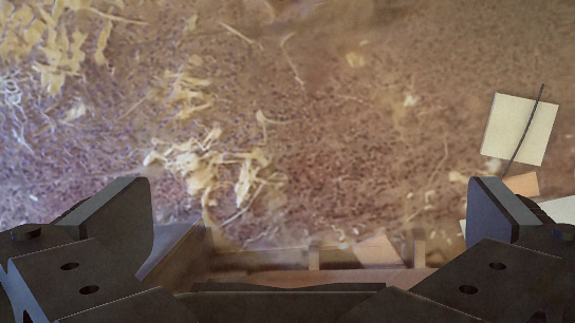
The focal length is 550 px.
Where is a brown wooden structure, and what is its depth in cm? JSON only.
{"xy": [200, 269], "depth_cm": 118.3}
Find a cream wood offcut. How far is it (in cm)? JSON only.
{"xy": [500, 143], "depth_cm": 121.6}
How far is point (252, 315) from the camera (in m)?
0.077
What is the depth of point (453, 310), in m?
0.063
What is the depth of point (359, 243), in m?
1.292
